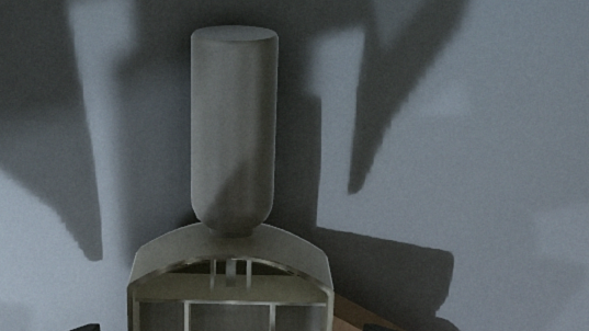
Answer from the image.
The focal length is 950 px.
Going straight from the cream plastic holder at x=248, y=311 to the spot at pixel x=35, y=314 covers 56 millimetres.
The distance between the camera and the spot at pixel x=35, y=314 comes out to 236 millimetres.
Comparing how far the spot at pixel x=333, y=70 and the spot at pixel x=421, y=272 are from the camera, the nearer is the spot at pixel x=333, y=70.
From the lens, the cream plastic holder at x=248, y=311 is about 225 millimetres away.
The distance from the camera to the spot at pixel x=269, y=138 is 207 millimetres.
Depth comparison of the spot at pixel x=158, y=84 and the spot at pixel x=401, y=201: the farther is the spot at pixel x=401, y=201.
